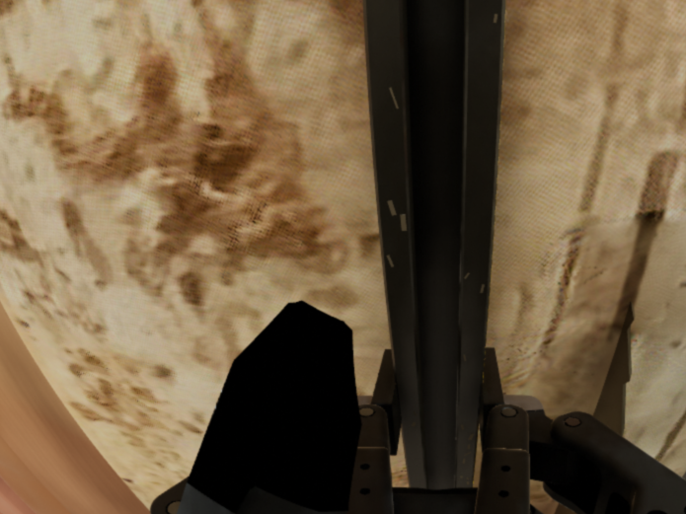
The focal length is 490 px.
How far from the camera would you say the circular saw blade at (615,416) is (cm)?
16.7cm
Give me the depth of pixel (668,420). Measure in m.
0.209m
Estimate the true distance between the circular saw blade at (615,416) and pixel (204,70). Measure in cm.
19.6cm
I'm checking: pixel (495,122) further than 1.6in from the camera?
yes
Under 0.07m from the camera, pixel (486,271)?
no
